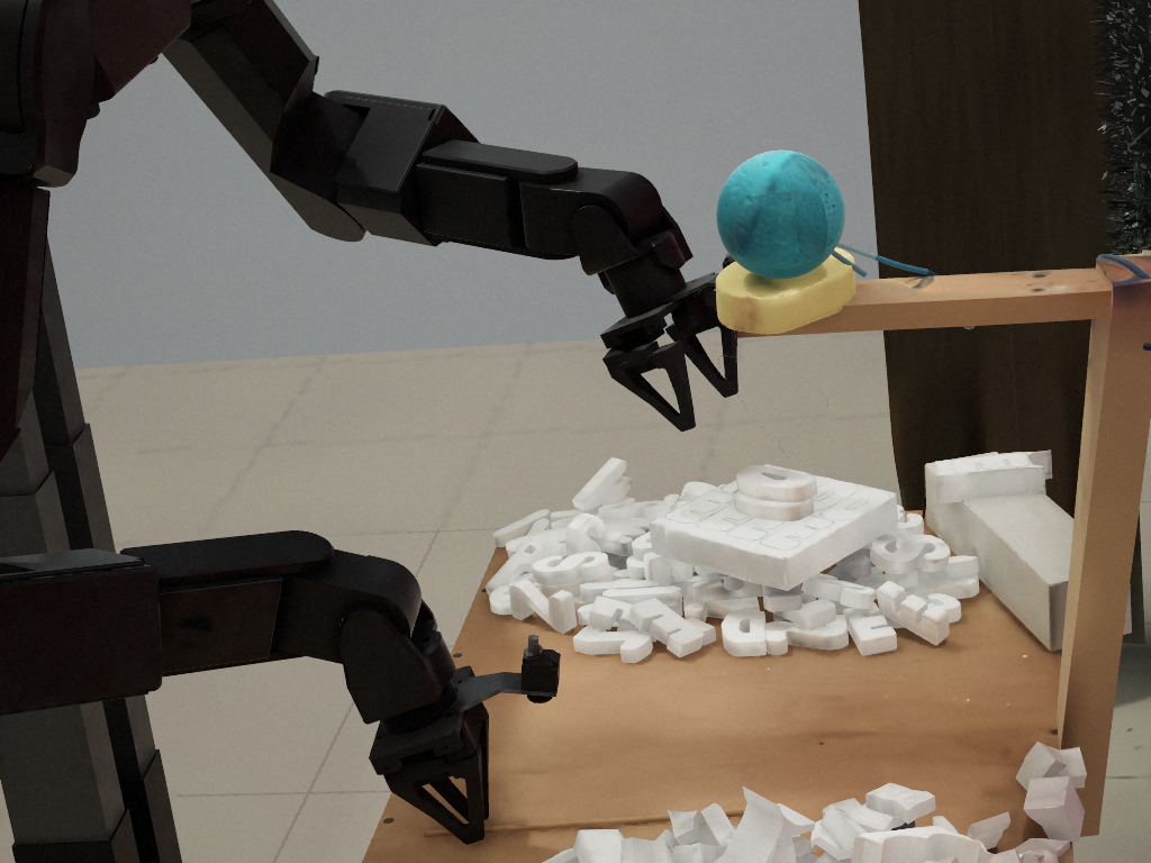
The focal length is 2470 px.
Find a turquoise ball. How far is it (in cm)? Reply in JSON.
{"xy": [760, 224], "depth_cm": 161.6}
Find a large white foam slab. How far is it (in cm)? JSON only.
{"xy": [701, 525], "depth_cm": 201.5}
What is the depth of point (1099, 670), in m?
1.73
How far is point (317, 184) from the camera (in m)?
2.16
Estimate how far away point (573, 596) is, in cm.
206.6
